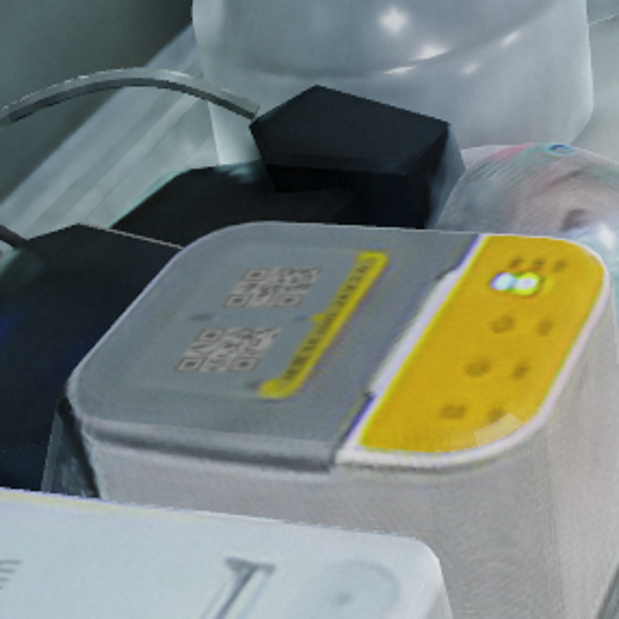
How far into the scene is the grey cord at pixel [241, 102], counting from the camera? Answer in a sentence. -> The photo places the grey cord at pixel [241, 102] at a depth of 0.713 metres.
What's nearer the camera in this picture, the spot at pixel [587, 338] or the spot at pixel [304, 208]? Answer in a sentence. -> The spot at pixel [587, 338] and the spot at pixel [304, 208] differ in depth, and the closer of them is the spot at pixel [587, 338].
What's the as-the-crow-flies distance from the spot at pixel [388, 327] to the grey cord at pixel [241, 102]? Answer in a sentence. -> The 3D distance between the spot at pixel [388, 327] and the grey cord at pixel [241, 102] comes to 0.215 metres.
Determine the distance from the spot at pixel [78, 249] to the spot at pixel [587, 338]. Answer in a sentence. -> The 3D distance between the spot at pixel [78, 249] and the spot at pixel [587, 338] comes to 0.235 metres.
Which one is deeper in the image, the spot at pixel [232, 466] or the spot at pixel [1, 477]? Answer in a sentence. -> Of the pair the spot at pixel [1, 477] and the spot at pixel [232, 466], the one farther out is the spot at pixel [1, 477].
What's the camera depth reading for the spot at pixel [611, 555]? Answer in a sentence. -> The distance from the camera to the spot at pixel [611, 555] is 0.548 metres.
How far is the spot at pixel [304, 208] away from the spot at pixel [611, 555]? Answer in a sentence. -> The Euclidean distance from the spot at pixel [304, 208] to the spot at pixel [611, 555] measures 0.201 metres.
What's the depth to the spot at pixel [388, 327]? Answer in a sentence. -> The distance from the camera to the spot at pixel [388, 327] comes out to 0.519 metres.
